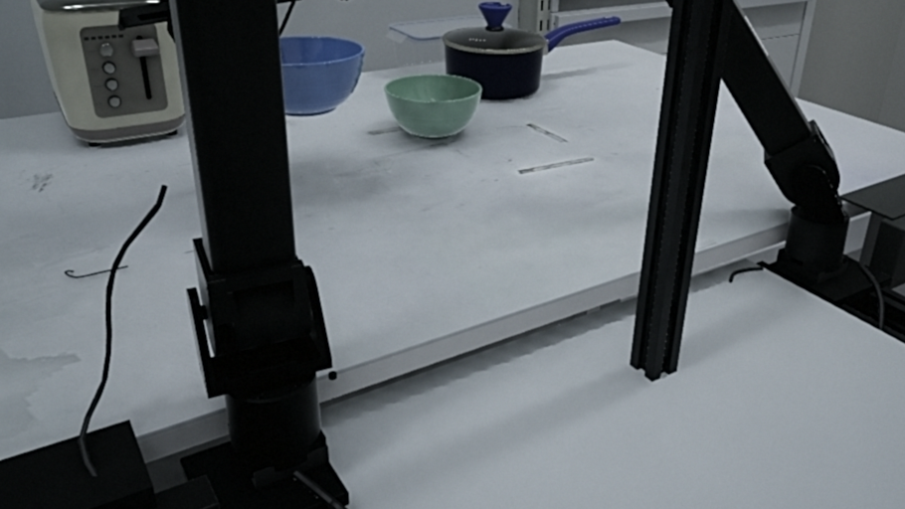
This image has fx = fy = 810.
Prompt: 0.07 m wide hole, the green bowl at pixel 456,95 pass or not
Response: no

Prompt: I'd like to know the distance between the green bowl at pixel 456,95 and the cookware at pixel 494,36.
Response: 0.15 m

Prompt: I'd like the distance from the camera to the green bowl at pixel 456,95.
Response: 1.13 m

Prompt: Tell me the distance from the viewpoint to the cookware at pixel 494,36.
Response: 1.23 m

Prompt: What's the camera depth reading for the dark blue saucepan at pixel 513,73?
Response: 1.22 m

